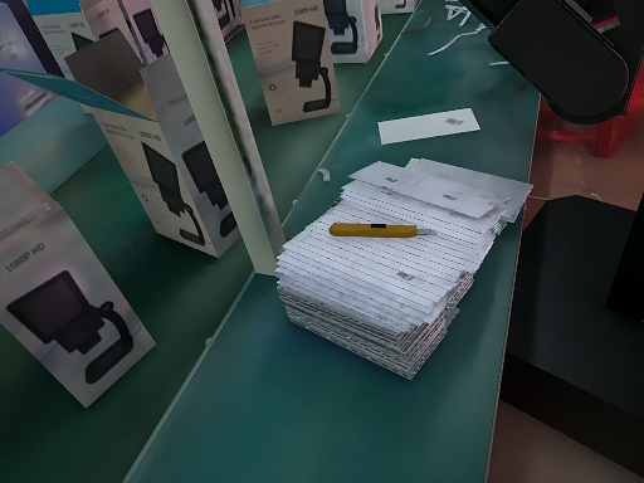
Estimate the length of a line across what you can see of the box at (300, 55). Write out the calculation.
Actual size ~ 14.5 cm
Endpoints: (255, 63), (330, 50)
Apparent size = sqrt((330 - 255)**2 + (63 - 50)**2) = 76 px
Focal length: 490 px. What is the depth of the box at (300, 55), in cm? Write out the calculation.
Distance from the camera = focal length * actual size / apparent size = 490 * 14.5 / 76 = 93.5 cm
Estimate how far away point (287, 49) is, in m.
0.922
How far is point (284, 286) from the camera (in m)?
0.557
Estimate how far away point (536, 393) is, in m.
1.127
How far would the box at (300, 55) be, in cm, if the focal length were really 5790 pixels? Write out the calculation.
Distance from the camera = focal length * actual size / apparent size = 5790 * 14.5 / 76 = 1104.7 cm
